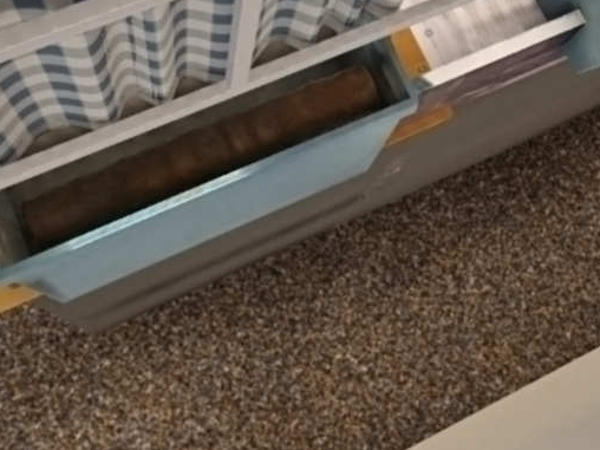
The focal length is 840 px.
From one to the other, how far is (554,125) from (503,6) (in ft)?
1.833

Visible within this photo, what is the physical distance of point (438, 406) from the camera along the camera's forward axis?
3.682ft

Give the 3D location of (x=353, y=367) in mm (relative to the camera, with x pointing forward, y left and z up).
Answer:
(1118, -72, -189)

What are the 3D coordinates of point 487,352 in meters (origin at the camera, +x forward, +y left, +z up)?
(1.144, -0.256, -0.174)

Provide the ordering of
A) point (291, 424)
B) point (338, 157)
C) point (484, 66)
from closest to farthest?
point (338, 157) < point (484, 66) < point (291, 424)

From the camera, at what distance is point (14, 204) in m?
0.481

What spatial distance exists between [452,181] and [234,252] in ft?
1.344

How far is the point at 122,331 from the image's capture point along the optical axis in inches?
42.88

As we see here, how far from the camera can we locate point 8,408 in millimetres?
1055

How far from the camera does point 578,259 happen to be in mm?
1186

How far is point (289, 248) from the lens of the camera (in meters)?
1.136

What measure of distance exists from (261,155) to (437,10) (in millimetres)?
125

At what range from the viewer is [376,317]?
1134 millimetres

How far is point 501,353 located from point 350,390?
0.709 ft

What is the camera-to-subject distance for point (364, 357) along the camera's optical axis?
112.2 cm

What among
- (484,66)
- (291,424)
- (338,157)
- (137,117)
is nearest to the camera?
(137,117)

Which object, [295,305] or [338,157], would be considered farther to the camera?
[295,305]

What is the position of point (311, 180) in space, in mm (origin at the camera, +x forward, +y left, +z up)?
(517, -7, 28)

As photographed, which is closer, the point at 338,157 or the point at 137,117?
the point at 137,117

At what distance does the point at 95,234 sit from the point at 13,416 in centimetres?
71.8

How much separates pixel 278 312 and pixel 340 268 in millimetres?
103

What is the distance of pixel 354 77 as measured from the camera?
0.466 metres
